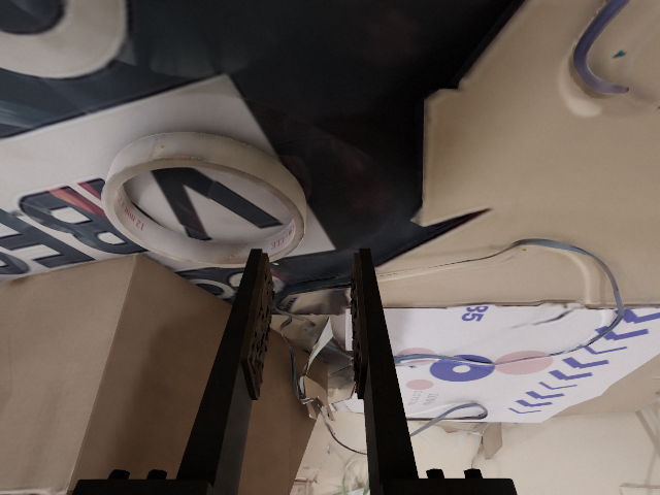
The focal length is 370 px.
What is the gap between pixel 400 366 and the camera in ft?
1.12

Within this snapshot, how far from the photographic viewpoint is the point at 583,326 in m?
0.27

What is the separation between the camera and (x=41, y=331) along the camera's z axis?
0.672ft

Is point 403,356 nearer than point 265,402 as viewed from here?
No

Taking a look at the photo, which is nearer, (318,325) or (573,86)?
(573,86)

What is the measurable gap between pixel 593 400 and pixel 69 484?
0.52 metres

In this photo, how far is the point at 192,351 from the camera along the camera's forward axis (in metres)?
0.23

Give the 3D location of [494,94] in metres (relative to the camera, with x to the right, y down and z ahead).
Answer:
(0.049, -0.046, 0.112)

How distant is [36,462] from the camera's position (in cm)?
16.3

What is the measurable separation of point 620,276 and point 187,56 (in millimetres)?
254

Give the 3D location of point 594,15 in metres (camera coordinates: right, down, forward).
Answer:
(0.064, -0.056, 0.091)

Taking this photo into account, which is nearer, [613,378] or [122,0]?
[122,0]

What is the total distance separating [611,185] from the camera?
14.9cm

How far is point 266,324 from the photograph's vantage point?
0.13 m

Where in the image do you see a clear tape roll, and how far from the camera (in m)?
[164,242], 0.185 m

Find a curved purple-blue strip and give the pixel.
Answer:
(602, 86)

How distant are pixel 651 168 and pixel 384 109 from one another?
0.342 feet

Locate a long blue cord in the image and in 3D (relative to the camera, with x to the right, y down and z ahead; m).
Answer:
(406, 359), at (0.066, 0.096, 0.319)

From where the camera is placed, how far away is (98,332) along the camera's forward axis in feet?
0.62

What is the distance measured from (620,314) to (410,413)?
0.855ft
